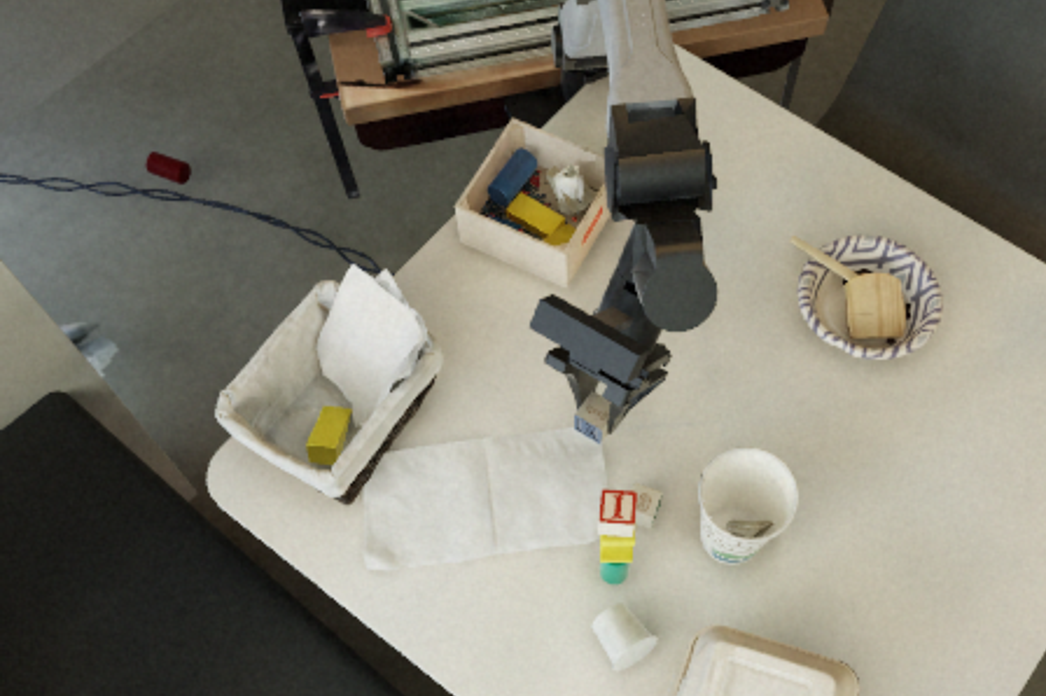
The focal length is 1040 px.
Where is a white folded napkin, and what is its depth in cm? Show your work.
Position in the image: (440, 512)
Opposite edges: (364, 514), (606, 481)
Apparent span = √((606 - 364)² + (514 - 481)²) = 244 px
True span ≈ 24.1 cm
Depth = focal length · true span / apparent span = 1040 · 24.1 / 244 = 102.7 cm
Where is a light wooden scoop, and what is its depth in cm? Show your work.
Position in the image: (883, 311)
Opposite edges: (875, 273), (875, 338)
Apparent span = 338 - 273 = 65 px
True span ≈ 6.9 cm
Depth = focal length · true span / apparent span = 1040 · 6.9 / 65 = 110.4 cm
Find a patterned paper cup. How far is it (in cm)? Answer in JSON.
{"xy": [771, 493], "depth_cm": 97.3}
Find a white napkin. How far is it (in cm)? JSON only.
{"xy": [377, 323], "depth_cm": 100.4}
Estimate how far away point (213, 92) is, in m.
2.12
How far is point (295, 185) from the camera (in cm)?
204.3
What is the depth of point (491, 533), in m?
1.02
